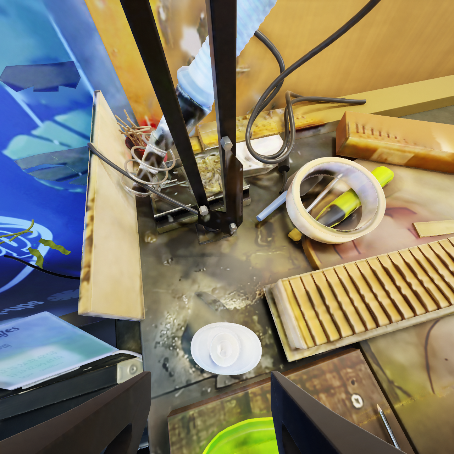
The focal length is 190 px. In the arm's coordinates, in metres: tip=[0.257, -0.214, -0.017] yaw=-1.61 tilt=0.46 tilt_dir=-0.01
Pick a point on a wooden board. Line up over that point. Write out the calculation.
Wooden board: at (114, 210)
Where the gripper would land: (217, 369)
Gap right in the image ≈ -0.104 m
Gap up in the image ≈ 0.120 m
Image right, in the arm's axes = (cos(yaw), sin(yaw)) = (cos(-1.61), sin(-1.61)) = (-0.039, -0.999)
Image up, in the arm's axes = (-sin(yaw), cos(yaw)) = (0.999, -0.039)
Move = gap right × image right + gap up × image up = -0.104 × (-0.039, -0.999) + 0.120 × (0.999, -0.039) = (0.124, 0.099) m
Target = tip + move = (0.257, -0.214) + (0.124, 0.099) = (0.381, -0.115) m
Distance to move = √(0.124² + 0.099²) = 0.159 m
Lined up before moving (within 0.02 m)? 0.159 ≥ 0.02, so no
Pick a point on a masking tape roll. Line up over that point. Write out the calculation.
Masking tape roll: at (358, 178)
Where the gripper would land: (217, 369)
Gap right in the image ≈ 0.150 m
Gap up in the image ≈ 0.168 m
Image right, in the arm's axes = (cos(yaw), sin(yaw)) = (cos(-1.61), sin(-1.61)) = (-0.039, -0.999)
Image up, in the arm's axes = (-sin(yaw), cos(yaw)) = (0.999, -0.039)
Move = gap right × image right + gap up × image up = 0.150 × (-0.039, -0.999) + 0.168 × (0.999, -0.039) = (0.162, -0.156) m
Target = tip + move = (0.257, -0.214) + (0.162, -0.156) = (0.419, -0.370) m
Distance to move = √(0.162² + (-0.156)²) = 0.225 m
Lined up before moving (within 0.02 m)? 0.225 ≥ 0.02, so no
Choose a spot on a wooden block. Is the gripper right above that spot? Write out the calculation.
Wooden block: at (378, 147)
Where the gripper would land: (217, 369)
Gap right in the image ≈ 0.203 m
Gap up in the image ≈ 0.232 m
Image right, in the arm's axes = (cos(yaw), sin(yaw)) = (cos(-1.61), sin(-1.61)) = (-0.039, -0.999)
Image up, in the arm's axes = (-sin(yaw), cos(yaw)) = (0.999, -0.039)
Move = gap right × image right + gap up × image up = 0.203 × (-0.039, -0.999) + 0.232 × (0.999, -0.039) = (0.224, -0.212) m
Target = tip + move = (0.257, -0.214) + (0.224, -0.212) = (0.481, -0.426) m
Distance to move = √(0.224² + (-0.212)²) = 0.308 m
Lined up (within 0.02 m)? 0.308 ≥ 0.02, so no
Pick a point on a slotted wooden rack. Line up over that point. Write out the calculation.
Slotted wooden rack: at (364, 313)
Where the gripper would land: (217, 369)
Gap right in the image ≈ 0.106 m
Gap up in the image ≈ 0.030 m
Image right, in the arm's axes = (cos(yaw), sin(yaw)) = (cos(-1.61), sin(-1.61)) = (-0.039, -0.999)
Image up, in the arm's axes = (-sin(yaw), cos(yaw)) = (0.999, -0.039)
Move = gap right × image right + gap up × image up = 0.106 × (-0.039, -0.999) + 0.030 × (0.999, -0.039) = (0.026, -0.107) m
Target = tip + move = (0.257, -0.214) + (0.026, -0.107) = (0.283, -0.321) m
Distance to move = √(0.026² + (-0.107)²) = 0.110 m
Lined up before moving (within 0.02 m)? 0.110 ≥ 0.02, so no
